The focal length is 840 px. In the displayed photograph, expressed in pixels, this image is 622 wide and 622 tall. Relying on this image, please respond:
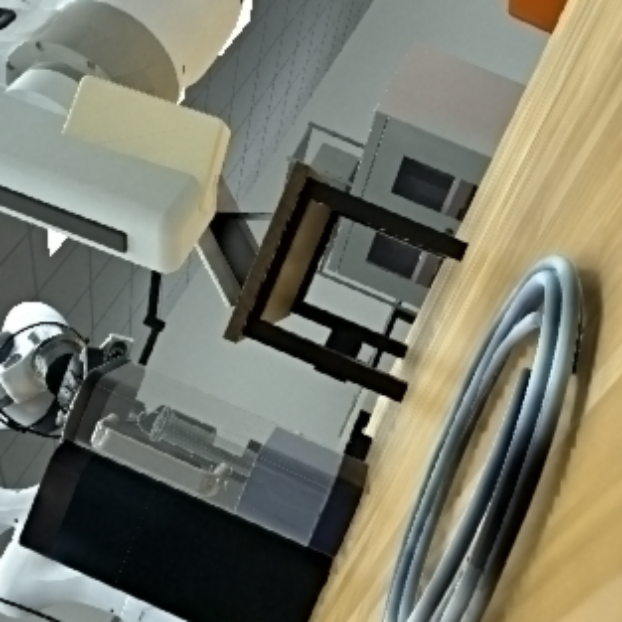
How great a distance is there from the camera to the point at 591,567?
0.157m

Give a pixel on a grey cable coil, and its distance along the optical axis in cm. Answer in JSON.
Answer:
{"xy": [462, 621], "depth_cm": 20.7}

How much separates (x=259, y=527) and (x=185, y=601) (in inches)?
4.05

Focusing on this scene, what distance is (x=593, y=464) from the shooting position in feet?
0.588

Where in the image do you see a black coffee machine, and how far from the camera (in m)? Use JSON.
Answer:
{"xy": [140, 543], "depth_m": 0.876}

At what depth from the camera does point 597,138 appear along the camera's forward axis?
34.2cm

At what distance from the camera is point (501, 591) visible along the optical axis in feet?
0.692

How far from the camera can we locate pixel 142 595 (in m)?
0.884

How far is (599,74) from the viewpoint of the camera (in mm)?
414

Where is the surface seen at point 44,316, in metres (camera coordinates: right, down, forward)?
(-0.424, 0.007, 1.364)

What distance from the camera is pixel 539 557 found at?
0.626 feet

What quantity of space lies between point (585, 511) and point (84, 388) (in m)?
0.755

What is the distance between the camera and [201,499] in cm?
89.0

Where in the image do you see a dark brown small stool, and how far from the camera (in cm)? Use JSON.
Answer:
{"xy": [314, 211], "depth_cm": 104.2}

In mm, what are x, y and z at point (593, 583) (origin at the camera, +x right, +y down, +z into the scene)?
(51, 49, 153)

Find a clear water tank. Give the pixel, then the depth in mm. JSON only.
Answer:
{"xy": [267, 460], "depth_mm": 856}
